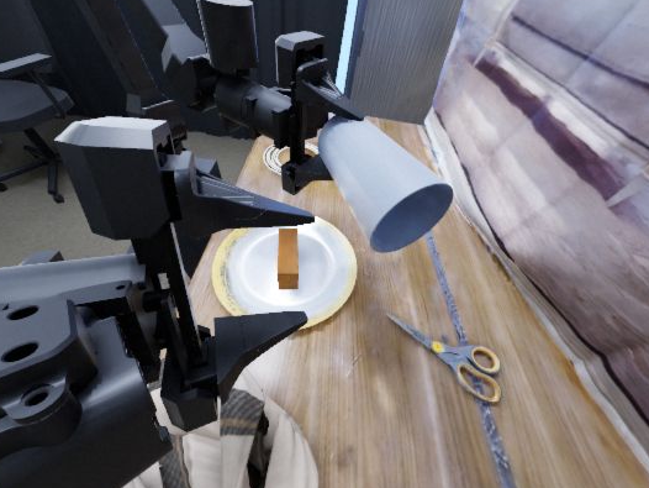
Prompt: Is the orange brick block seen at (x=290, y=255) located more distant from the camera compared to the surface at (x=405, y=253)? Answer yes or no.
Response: no

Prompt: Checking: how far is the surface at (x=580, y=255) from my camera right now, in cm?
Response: 33.0 centimeters

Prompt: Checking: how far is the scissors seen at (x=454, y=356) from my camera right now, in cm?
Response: 36.8 centimeters

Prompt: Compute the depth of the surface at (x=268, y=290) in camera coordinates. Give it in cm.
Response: 41.9 centimeters

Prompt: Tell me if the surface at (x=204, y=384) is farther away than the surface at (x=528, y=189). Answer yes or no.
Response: no

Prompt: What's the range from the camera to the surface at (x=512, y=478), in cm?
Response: 28.7 centimeters

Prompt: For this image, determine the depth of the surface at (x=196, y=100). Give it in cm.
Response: 34.7 centimeters

